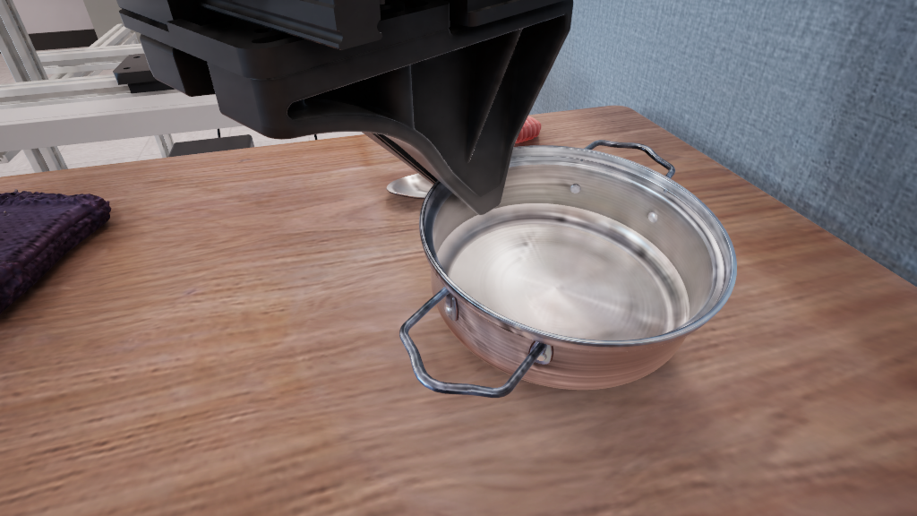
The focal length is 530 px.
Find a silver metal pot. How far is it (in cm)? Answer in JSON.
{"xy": [629, 245], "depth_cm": 21.0}
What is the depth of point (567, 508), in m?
0.147
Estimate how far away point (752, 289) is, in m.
0.224
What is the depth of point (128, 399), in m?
0.183
